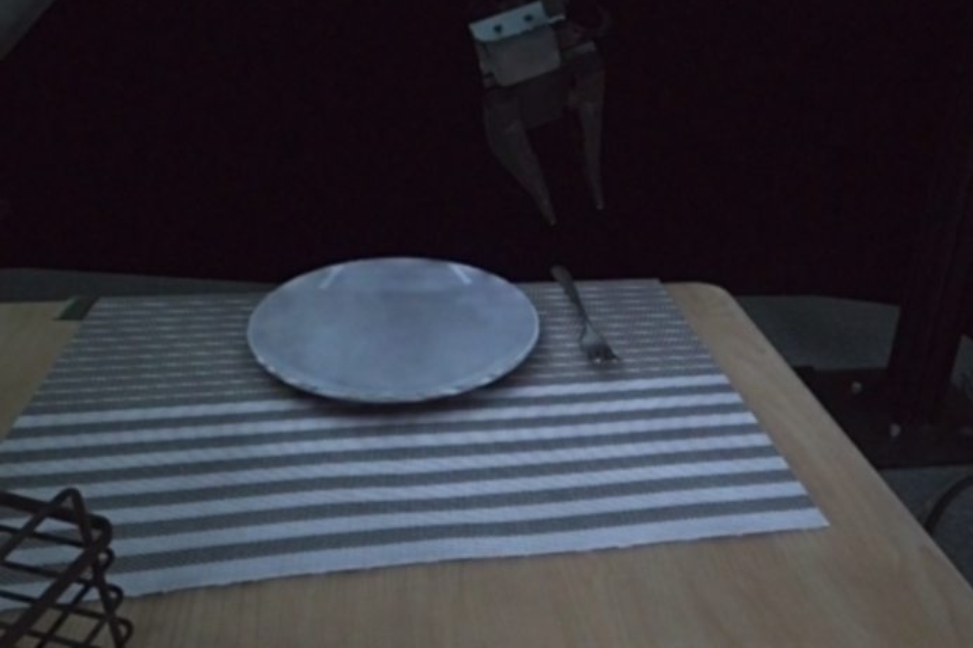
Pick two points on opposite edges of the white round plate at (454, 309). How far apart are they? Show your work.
True size ≈ 20.3 cm
Edge pixels: (246, 330), (538, 330)
Apparent size = 538 - 246 = 292 px
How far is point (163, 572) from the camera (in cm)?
38.7
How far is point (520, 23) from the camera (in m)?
0.51
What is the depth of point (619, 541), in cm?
42.2
